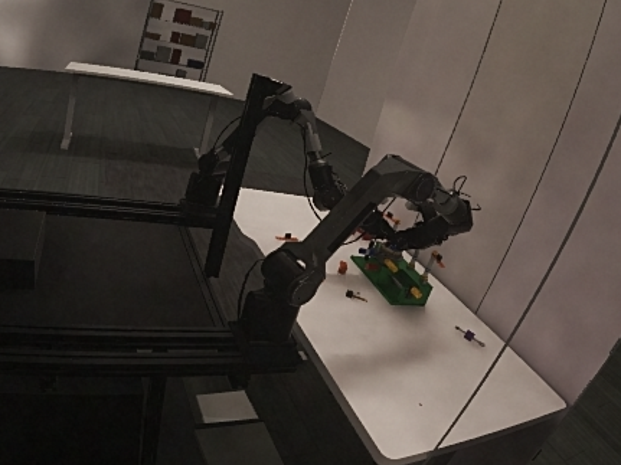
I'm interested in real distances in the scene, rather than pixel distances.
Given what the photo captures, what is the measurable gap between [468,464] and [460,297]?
51.7cm

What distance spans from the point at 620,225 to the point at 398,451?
72.6 cm

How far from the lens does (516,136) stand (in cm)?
117.6

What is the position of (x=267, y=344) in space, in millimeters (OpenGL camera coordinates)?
(-76, -197, -778)

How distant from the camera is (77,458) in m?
0.905

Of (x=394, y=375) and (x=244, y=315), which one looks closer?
(x=244, y=315)

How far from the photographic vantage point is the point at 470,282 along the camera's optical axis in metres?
1.286

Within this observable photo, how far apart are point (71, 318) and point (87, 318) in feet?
0.100

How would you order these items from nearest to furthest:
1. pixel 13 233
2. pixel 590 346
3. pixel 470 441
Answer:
pixel 470 441
pixel 13 233
pixel 590 346

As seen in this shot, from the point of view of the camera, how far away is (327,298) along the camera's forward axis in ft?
3.559

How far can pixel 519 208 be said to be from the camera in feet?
3.772

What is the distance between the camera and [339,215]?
0.762m

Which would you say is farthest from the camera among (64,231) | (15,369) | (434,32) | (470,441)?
(434,32)

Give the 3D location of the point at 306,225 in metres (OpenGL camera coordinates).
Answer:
(-0.014, 0.024, -1.498)

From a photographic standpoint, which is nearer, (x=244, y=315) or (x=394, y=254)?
(x=244, y=315)

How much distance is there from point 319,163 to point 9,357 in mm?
810

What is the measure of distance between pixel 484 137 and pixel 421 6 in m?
0.671

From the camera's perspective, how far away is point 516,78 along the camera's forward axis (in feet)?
3.899

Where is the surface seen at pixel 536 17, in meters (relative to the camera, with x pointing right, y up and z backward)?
(0.658, 0.641, -1.119)

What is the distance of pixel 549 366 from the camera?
3.331 ft

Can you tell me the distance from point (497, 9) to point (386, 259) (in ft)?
2.935

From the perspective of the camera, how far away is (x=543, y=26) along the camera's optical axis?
1.095m

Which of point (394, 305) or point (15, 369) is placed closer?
point (15, 369)
